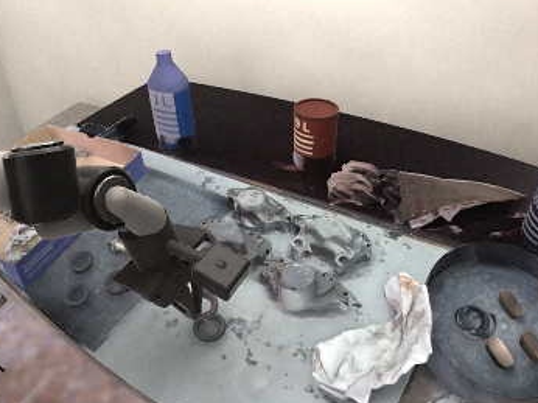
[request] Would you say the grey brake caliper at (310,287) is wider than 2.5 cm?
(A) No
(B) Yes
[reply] B
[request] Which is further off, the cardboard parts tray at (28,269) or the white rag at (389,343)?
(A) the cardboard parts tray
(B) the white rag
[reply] A
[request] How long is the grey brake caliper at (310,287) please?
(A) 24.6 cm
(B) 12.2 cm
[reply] B
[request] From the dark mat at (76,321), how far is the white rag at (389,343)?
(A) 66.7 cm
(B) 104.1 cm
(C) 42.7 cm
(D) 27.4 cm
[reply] C
